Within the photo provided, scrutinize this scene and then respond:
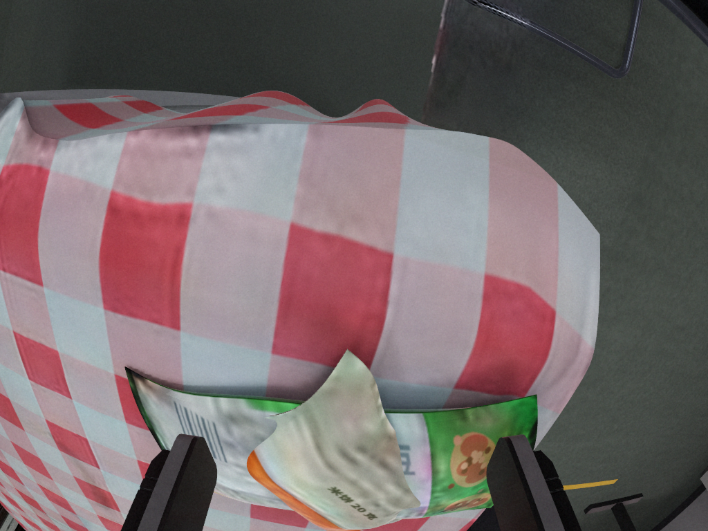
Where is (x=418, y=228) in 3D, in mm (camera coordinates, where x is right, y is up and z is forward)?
(27, 15, 147)

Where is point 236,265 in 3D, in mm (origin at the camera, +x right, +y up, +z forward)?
(-45, 0, 135)

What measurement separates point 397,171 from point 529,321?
0.290 feet

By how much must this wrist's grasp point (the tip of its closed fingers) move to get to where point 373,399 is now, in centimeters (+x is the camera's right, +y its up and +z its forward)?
(0.8, 0.4, 3.0)

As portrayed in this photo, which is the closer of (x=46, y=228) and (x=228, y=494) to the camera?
(x=46, y=228)

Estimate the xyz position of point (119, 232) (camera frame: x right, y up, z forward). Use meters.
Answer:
(-0.098, 0.014, 0.130)

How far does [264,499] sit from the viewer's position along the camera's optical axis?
161mm

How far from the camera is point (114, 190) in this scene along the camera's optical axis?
13.2 cm

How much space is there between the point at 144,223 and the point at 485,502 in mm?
230

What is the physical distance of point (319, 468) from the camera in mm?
133

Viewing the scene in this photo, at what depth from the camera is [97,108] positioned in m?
0.193

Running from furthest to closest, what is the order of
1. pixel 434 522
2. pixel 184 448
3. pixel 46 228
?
pixel 434 522 → pixel 46 228 → pixel 184 448

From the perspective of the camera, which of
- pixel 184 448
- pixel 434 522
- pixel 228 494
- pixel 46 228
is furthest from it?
pixel 434 522

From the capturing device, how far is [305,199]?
0.469ft

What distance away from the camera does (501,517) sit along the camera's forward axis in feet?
0.262

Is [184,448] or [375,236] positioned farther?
[375,236]

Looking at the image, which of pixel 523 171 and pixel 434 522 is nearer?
pixel 523 171

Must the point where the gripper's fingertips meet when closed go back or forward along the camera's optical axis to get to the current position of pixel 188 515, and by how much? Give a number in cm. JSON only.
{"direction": "back", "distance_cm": 2.7}

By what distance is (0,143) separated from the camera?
125mm

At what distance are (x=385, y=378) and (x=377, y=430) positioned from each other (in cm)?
2.4

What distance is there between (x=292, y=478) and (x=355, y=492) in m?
0.029

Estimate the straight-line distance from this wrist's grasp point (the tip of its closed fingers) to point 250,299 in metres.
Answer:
0.068

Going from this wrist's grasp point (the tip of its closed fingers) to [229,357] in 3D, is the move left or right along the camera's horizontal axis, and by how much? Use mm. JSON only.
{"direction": "left", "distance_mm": 52}

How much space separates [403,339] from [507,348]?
4.8 cm

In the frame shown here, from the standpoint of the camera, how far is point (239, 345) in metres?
0.144

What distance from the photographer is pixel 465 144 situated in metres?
0.158

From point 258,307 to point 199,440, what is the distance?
0.195 ft
